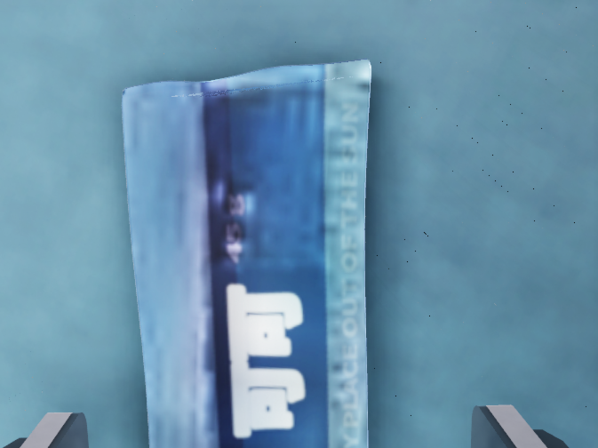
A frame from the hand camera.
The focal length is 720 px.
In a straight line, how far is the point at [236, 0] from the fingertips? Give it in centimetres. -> 10.0 cm.
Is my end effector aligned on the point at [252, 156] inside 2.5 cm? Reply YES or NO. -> NO.
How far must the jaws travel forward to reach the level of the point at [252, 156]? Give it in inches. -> 0.4 in.
